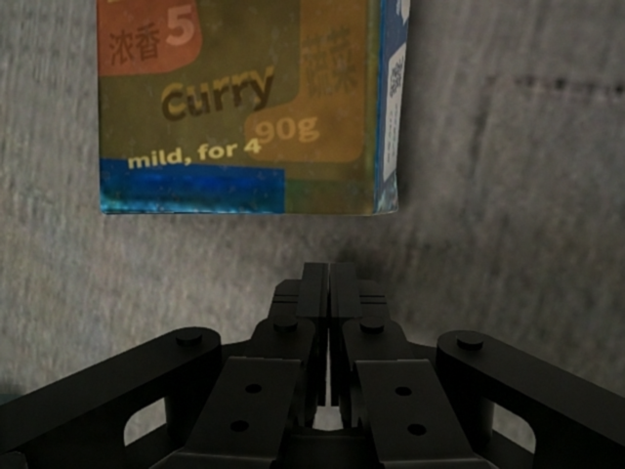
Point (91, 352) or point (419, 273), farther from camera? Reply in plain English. It would be point (91, 352).
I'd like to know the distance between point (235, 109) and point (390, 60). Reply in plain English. Straight line: 41 mm.
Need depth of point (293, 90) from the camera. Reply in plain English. The camera is 141 mm from point (293, 90).
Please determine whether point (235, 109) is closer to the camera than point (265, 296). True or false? true
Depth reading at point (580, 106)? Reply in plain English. It's 140 mm away.
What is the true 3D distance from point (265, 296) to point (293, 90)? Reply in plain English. About 68 mm apart.
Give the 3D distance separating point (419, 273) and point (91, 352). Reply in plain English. My estimate is 127 mm.
